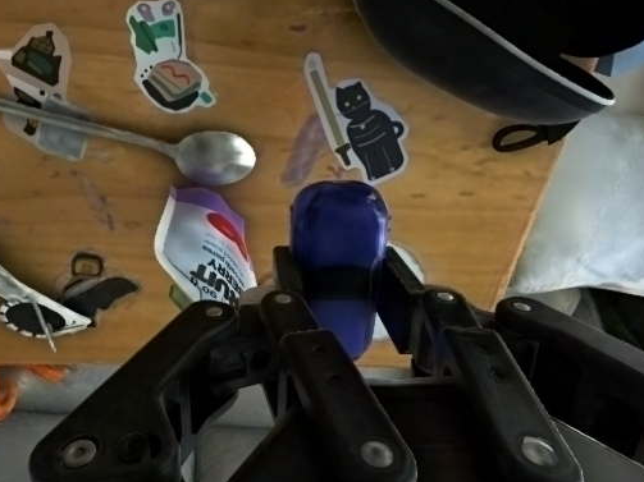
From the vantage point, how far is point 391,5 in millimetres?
201

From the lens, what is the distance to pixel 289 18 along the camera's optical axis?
25.1cm

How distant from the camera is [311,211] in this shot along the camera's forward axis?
149mm

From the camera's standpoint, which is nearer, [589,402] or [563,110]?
[589,402]

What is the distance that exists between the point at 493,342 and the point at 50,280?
0.996ft

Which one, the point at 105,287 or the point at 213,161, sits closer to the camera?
the point at 213,161

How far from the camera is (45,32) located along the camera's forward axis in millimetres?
232

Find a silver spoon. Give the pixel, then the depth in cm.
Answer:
(211, 164), 27.1 cm

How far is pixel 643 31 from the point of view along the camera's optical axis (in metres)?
0.26

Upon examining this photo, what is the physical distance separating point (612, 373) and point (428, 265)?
24.5cm

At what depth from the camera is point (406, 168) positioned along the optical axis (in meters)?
0.31

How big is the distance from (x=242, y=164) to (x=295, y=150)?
0.03 metres

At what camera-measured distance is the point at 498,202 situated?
1.105ft

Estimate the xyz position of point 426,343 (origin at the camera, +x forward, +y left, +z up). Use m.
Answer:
(0.134, -0.028, -0.028)

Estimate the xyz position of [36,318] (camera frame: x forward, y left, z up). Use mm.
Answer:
(311, 200, -55)

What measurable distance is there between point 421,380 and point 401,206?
230 mm

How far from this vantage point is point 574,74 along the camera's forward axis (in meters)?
0.28
